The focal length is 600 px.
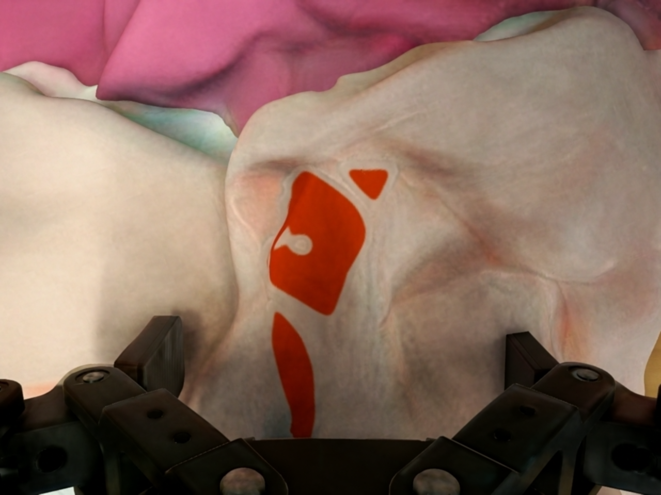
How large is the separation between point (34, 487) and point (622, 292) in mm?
159

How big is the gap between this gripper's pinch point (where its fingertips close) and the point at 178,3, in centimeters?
11.4

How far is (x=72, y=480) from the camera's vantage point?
4.73 inches

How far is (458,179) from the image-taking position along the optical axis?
145 mm

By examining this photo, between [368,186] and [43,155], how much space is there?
10.7 centimetres

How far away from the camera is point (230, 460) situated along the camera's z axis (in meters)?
0.084

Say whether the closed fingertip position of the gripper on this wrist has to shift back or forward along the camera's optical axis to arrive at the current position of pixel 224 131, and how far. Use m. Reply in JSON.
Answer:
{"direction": "forward", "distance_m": 0.028}

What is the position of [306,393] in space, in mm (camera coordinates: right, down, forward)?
(-5, 33, 136)

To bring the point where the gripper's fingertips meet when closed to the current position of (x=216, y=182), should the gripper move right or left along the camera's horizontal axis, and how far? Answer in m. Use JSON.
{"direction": "left", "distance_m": 0.034}

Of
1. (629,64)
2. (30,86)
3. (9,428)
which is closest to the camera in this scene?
(9,428)

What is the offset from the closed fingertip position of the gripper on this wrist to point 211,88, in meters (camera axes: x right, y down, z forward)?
(-0.043, -0.081, 0.028)

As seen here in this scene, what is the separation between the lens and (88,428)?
0.360 ft

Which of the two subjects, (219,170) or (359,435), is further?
(219,170)

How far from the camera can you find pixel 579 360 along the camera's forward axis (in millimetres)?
184

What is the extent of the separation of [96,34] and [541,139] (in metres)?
0.168

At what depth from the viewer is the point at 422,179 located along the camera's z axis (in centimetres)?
14.6

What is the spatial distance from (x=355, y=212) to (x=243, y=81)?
9.0 centimetres

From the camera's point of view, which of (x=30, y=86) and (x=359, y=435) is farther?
(x=30, y=86)

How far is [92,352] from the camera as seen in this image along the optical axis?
17.3 centimetres

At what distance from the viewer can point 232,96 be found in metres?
0.204

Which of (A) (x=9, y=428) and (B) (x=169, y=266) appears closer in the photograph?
(A) (x=9, y=428)

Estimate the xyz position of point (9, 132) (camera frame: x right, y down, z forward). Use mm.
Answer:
(-99, -36, 185)

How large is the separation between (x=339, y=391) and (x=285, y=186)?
5.2 centimetres

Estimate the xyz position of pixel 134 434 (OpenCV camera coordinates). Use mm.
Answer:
(-31, 29, 94)

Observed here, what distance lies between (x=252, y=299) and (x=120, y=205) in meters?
0.053

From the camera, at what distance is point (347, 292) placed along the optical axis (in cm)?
12.8

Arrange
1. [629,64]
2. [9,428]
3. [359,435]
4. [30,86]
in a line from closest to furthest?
1. [9,428]
2. [359,435]
3. [629,64]
4. [30,86]
